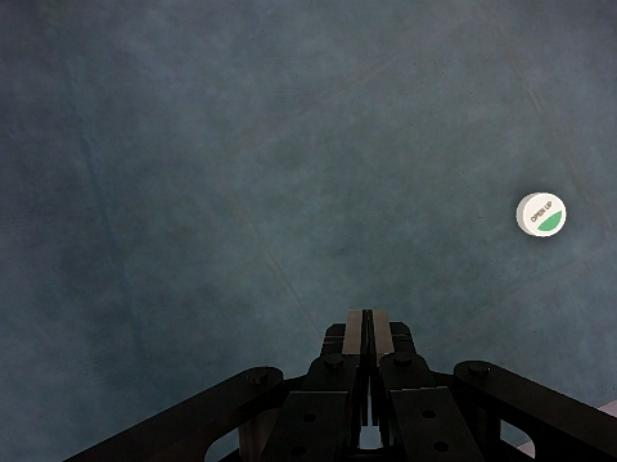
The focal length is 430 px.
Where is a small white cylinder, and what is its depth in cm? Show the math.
Pixel: (535, 211)
Edges: (517, 214), (565, 214)
Apparent span = 565 - 517 = 48 px
Real span: about 3.2 cm
Distance from the camera = focal length * real span / apparent span = 430 * 3.2 / 48 = 28.7 cm
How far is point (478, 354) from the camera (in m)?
0.323
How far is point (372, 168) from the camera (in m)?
0.312
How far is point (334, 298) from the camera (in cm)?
31.9
